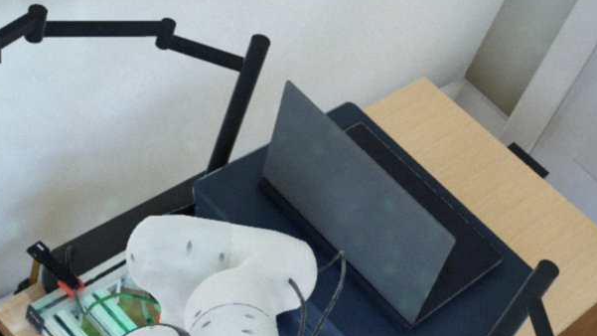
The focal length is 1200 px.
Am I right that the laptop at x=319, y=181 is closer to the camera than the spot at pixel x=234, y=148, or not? Yes.
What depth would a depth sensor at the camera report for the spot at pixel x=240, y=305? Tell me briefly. 1.41 meters, roughly.
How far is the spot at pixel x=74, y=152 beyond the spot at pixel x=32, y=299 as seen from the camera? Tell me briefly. Roughly 0.44 meters.
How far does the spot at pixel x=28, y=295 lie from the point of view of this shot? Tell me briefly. Maybe 1.93 meters.
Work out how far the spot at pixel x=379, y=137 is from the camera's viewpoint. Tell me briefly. Maybe 2.14 meters.
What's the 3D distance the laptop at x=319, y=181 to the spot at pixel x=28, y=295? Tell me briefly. Somewhere around 0.51 meters.
